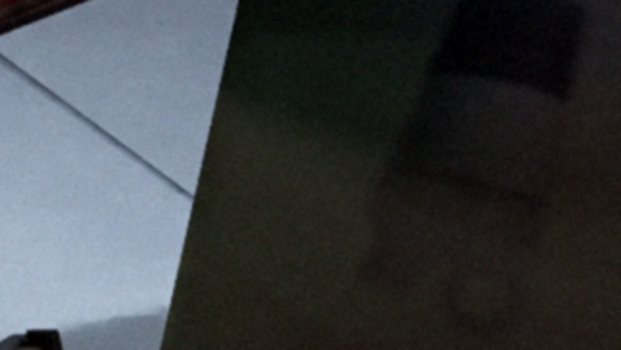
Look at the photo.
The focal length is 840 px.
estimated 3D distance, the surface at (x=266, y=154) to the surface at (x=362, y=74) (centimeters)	1.7
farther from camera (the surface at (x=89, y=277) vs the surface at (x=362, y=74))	surface at (x=89, y=277)
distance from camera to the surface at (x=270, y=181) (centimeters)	10.3
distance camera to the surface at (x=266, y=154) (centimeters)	10.5
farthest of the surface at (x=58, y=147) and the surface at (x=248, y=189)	surface at (x=58, y=147)
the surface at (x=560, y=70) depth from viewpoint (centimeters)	10.8
